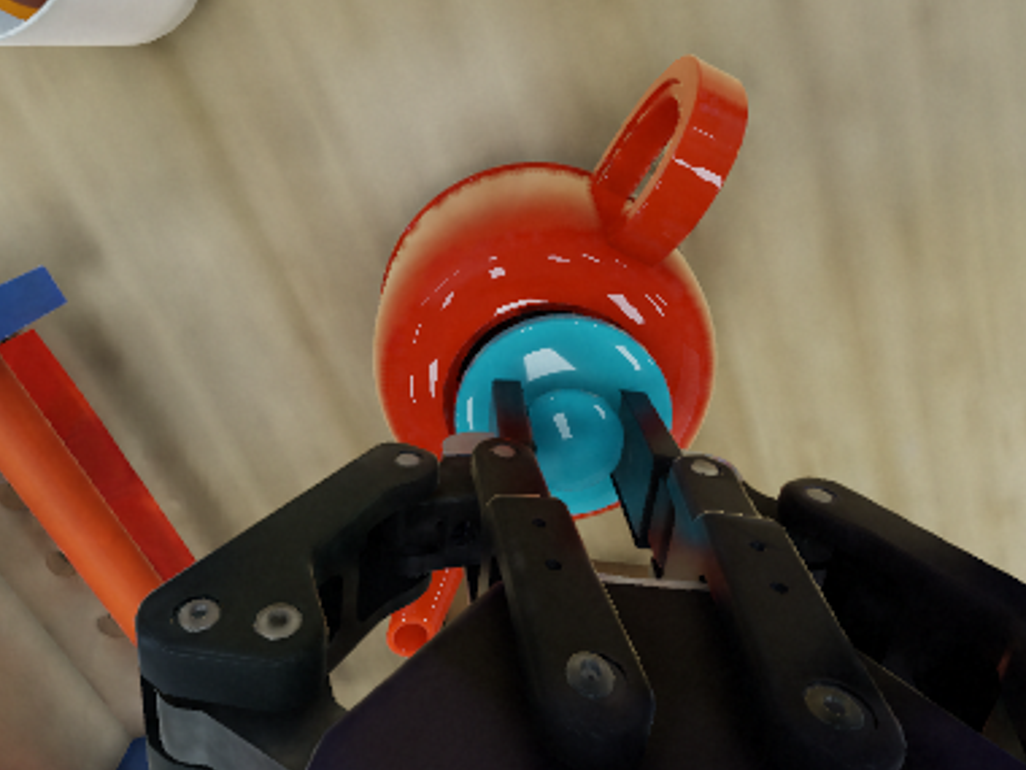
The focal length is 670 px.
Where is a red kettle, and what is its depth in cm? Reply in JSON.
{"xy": [560, 258], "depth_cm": 16.8}
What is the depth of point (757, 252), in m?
0.245
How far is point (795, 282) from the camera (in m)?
0.249
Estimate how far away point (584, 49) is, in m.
0.224
